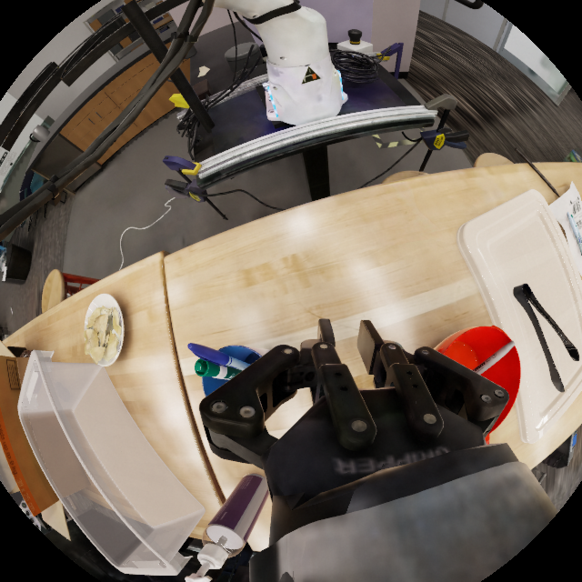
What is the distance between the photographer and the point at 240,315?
1.095 ft

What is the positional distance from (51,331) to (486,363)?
928 millimetres

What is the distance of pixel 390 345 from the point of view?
120 millimetres

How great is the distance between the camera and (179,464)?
311 millimetres

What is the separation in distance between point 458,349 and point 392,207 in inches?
8.91

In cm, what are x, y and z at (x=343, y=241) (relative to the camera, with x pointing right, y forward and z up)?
(7.3, 32.5, 6.9)

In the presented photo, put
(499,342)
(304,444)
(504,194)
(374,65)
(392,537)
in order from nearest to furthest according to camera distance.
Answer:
1. (392,537)
2. (304,444)
3. (499,342)
4. (504,194)
5. (374,65)

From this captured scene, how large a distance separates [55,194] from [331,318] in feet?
0.999

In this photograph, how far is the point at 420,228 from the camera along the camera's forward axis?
1.011 ft

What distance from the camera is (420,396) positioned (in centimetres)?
7.4

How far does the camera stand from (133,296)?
37.7cm

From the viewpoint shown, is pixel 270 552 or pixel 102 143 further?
pixel 102 143

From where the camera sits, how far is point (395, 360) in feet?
0.346

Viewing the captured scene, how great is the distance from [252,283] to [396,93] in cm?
58.9

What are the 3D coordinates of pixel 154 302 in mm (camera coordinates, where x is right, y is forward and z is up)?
(-236, 366, -20)

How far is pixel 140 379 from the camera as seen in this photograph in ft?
1.142

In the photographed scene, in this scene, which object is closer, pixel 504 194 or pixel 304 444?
pixel 304 444
